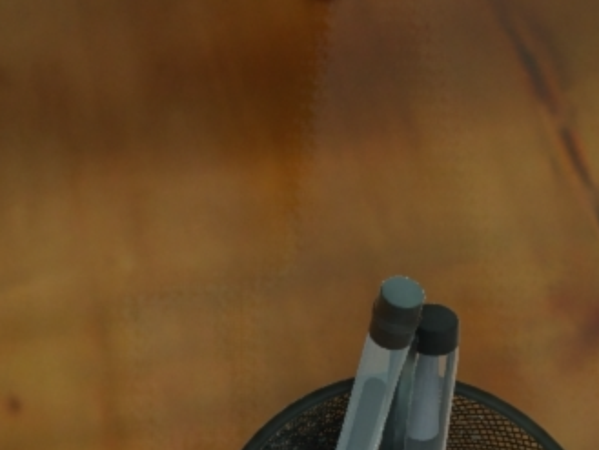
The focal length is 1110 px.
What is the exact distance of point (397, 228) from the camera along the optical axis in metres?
0.38

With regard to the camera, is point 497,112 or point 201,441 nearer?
point 201,441

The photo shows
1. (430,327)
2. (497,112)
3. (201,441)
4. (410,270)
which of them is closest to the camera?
(430,327)

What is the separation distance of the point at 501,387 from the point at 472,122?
0.10 meters

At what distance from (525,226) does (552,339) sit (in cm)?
4.1

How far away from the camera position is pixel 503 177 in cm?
39.3

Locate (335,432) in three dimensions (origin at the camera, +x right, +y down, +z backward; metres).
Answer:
(0.009, 0.053, -0.282)

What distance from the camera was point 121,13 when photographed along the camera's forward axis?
40.9 centimetres

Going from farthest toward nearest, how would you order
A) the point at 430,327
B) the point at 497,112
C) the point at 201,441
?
the point at 497,112 > the point at 201,441 > the point at 430,327

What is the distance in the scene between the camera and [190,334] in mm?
363

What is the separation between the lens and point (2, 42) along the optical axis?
402 millimetres

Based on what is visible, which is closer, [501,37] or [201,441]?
[201,441]

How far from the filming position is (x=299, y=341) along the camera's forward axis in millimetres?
365

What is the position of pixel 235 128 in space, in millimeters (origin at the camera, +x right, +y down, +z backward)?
(-23, -34, -394)

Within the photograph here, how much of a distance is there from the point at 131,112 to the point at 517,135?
13.8 centimetres

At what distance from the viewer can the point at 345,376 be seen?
361 millimetres

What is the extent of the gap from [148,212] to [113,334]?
4.5 centimetres

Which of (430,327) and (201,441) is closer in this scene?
(430,327)

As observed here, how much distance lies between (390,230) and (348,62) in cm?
6.7

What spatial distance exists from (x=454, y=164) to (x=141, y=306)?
121 mm

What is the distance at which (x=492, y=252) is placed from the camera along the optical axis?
0.38m

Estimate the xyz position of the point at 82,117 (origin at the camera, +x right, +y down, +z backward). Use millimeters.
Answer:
(-77, -38, -392)

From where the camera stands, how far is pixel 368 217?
0.38 metres
